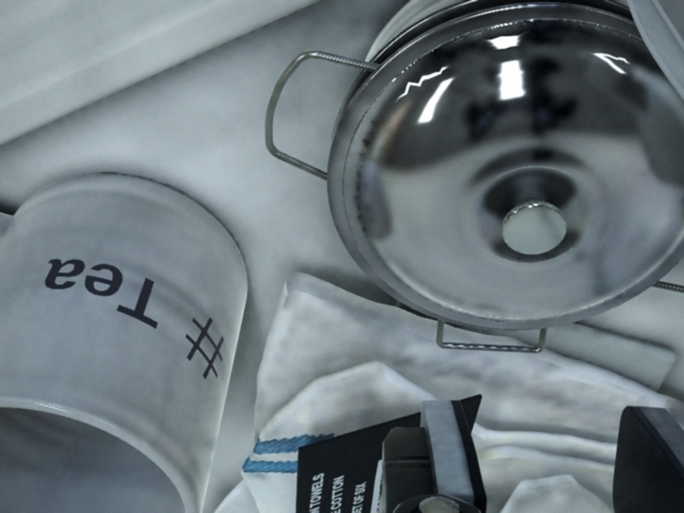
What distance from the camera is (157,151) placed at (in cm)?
28.1

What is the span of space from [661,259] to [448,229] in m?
0.058

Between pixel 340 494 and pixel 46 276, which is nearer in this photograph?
pixel 46 276

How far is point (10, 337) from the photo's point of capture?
0.229 meters

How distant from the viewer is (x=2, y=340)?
229mm

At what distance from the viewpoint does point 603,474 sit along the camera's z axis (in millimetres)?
313

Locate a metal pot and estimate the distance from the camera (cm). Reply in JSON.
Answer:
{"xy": [412, 50], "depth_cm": 20.9}

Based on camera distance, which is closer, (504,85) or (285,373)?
(504,85)

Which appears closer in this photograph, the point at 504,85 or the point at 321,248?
the point at 504,85

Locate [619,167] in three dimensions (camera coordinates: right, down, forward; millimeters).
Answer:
(65, -21, 214)

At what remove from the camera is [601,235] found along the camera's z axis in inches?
8.91

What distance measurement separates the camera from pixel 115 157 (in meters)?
0.284

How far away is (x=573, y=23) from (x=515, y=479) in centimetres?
17.1

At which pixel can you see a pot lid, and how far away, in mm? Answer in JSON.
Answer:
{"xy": [608, 153], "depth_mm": 212}

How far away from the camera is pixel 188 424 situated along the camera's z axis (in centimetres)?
23.8

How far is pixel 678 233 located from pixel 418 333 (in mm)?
96

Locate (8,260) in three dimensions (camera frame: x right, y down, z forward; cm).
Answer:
(-9.4, 0.1, 26.0)

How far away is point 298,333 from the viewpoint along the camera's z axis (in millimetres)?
297

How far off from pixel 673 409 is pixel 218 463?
0.583 feet
